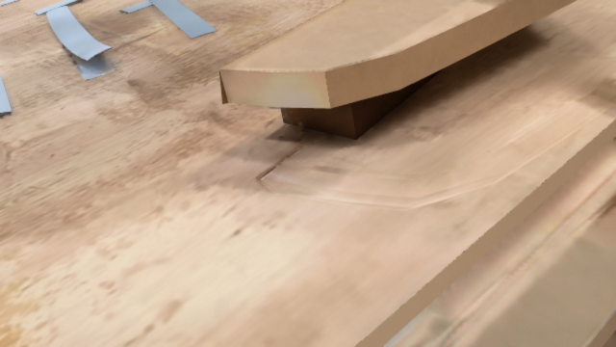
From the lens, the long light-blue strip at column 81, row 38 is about 0.763 m away.
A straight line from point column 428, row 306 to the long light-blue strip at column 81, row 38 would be 0.650 m long.
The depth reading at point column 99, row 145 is 0.488 m.
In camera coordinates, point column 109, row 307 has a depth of 0.311 m.
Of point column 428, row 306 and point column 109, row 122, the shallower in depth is point column 428, row 306.
